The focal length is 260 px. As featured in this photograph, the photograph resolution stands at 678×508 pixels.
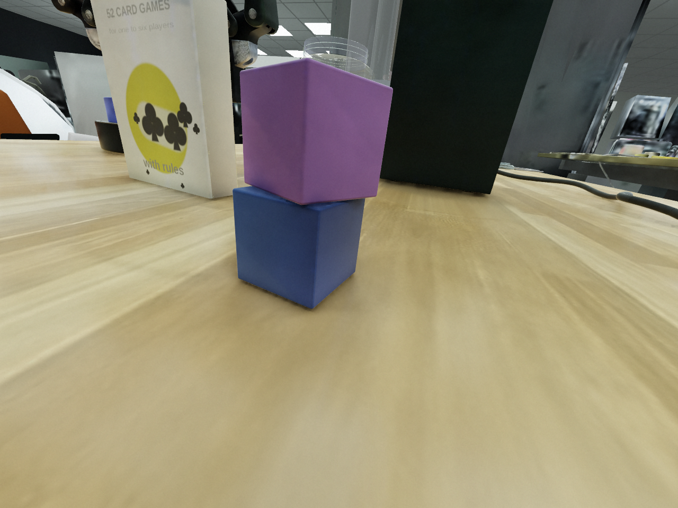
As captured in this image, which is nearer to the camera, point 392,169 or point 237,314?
point 237,314

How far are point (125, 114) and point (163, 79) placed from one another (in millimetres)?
47

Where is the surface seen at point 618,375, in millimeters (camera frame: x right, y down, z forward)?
(59, 26, 56)

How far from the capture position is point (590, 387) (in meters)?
0.052

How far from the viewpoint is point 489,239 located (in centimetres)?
13.5

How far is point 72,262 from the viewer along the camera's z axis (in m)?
0.075

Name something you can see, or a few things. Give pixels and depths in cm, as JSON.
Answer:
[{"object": "purple cube", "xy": [299, 110], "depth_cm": 4.8}, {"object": "blue cube", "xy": [267, 236], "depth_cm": 6.4}, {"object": "white box", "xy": [159, 91], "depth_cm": 14.4}]

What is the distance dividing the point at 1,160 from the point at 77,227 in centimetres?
19.8

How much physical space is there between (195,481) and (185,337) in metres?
0.027

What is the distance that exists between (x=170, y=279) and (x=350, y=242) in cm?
5.1

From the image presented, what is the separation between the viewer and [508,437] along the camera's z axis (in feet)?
0.134

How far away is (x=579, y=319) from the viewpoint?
74mm

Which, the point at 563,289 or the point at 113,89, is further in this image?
the point at 113,89

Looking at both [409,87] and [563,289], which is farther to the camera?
[409,87]

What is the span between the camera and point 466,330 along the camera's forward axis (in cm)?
6.4

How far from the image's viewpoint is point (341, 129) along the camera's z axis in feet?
0.180

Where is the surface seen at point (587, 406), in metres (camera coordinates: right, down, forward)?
(0.045, 0.028, 0.048)

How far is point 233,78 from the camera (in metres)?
0.189
